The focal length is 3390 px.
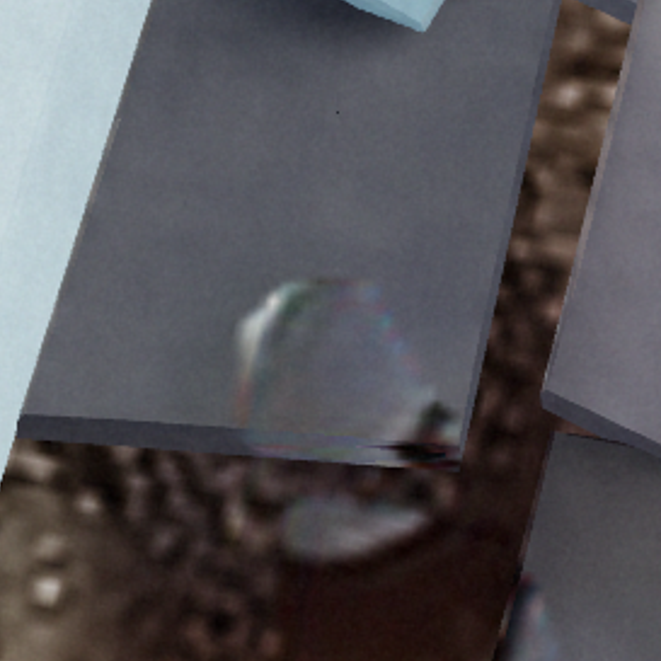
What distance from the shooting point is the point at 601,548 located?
317 millimetres

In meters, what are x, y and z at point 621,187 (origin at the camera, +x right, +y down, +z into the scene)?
(0.028, -0.014, 0.329)

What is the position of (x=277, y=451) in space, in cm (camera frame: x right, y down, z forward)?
(-0.5, 1.1, 31.6)

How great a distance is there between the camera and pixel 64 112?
13.41 inches

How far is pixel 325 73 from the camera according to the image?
33.1 cm

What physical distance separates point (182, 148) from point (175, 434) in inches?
1.20

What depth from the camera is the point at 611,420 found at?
318mm

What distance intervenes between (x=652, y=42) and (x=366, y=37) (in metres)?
0.028

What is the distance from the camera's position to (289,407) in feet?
1.032

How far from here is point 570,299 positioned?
32.4cm

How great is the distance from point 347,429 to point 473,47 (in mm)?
42

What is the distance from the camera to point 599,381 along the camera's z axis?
320mm

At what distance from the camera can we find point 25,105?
0.338m

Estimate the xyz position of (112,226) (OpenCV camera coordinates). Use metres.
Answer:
(-0.021, -0.010, 0.327)

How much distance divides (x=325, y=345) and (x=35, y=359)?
0.118 ft

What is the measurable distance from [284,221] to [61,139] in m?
0.029

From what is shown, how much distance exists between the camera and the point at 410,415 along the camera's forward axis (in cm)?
31.2
